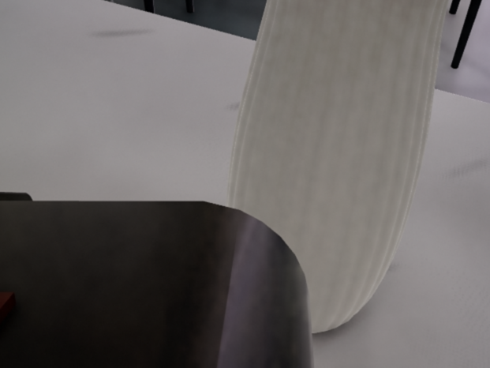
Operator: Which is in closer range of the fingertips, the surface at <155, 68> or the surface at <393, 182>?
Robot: The surface at <393, 182>.
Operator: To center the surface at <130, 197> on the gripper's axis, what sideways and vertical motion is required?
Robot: Left by 10.3cm / down by 9.8cm.
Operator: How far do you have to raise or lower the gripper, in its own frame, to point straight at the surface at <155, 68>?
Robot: Down by 3.6cm.
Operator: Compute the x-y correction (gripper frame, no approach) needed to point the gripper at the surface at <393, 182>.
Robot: Right by 4.5cm / down by 4.1cm.
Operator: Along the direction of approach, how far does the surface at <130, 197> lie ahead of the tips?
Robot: 26.2cm.
